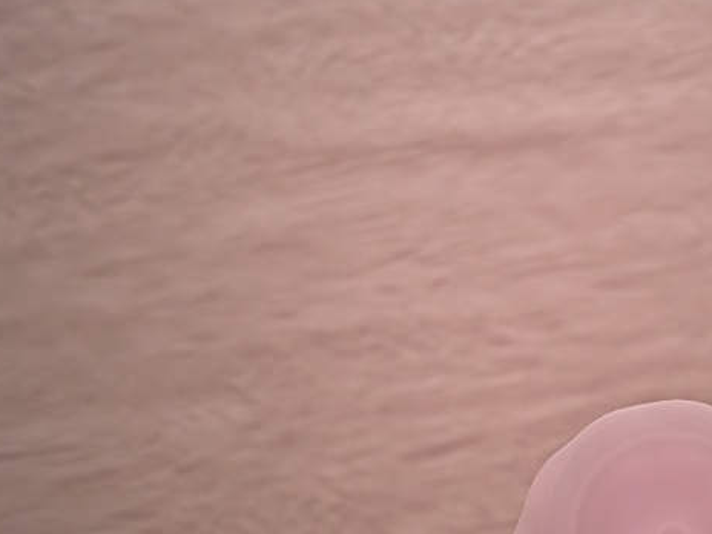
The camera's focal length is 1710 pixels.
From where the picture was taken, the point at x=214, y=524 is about 495 mm away.
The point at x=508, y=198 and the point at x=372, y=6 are 65 mm apart.
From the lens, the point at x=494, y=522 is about 479 mm away.
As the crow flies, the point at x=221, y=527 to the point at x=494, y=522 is 78 mm.
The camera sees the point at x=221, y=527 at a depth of 494 mm.
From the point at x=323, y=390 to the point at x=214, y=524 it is 50 mm.
